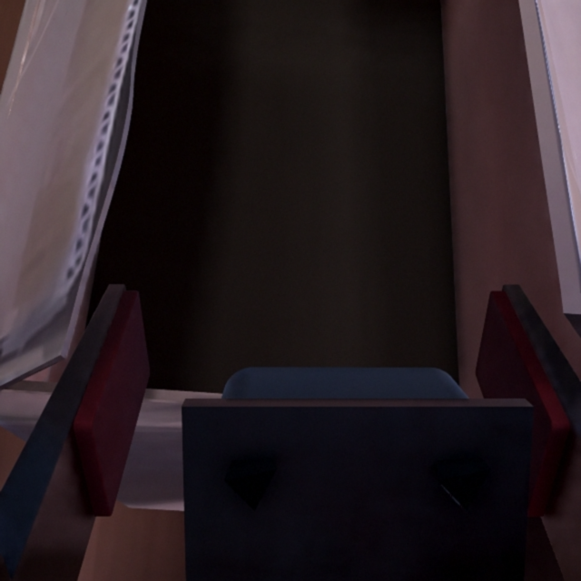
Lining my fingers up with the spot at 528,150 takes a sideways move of 79 millimeters to the right.
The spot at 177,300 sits 155 millimeters from the gripper's fingertips.
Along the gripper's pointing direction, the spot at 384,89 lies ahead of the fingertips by 228 millimeters.
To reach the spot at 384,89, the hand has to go right.
